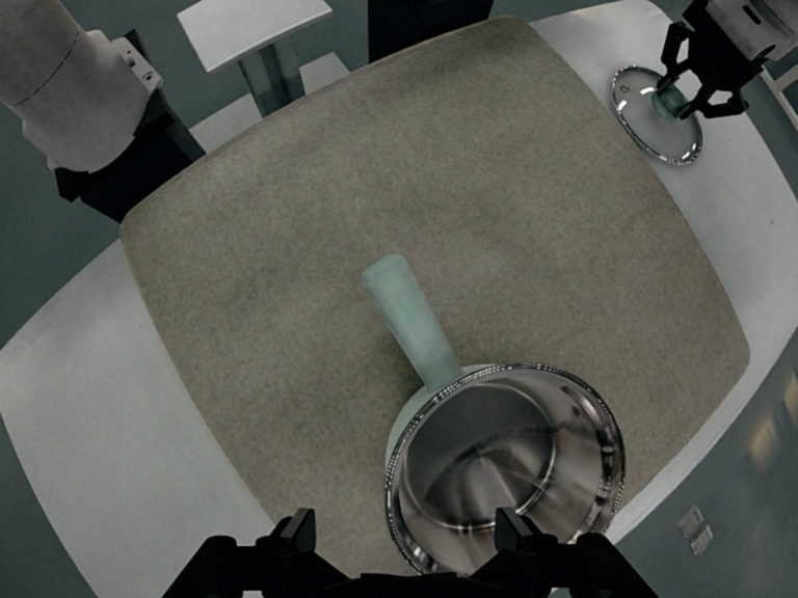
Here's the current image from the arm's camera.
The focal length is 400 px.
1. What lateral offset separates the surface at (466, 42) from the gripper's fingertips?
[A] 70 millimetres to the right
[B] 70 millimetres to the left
[A] 70 millimetres to the right
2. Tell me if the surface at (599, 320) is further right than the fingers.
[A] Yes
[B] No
[A] Yes
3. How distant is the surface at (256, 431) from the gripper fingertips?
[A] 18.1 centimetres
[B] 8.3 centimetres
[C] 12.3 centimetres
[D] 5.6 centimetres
[A] 18.1 centimetres
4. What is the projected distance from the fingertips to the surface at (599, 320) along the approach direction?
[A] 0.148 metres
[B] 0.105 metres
[A] 0.148 metres
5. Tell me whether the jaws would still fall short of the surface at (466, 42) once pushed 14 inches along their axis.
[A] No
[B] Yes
[A] No
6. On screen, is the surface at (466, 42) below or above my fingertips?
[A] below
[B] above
[B] above
